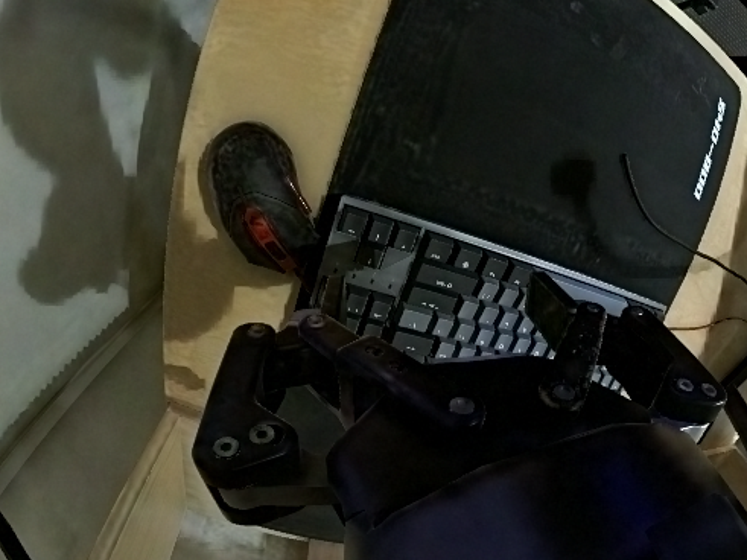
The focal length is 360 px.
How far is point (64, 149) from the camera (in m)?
0.435
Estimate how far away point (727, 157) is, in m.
0.257
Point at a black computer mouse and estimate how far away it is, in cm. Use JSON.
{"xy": [260, 213], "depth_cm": 24.2}
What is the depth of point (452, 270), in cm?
26.4
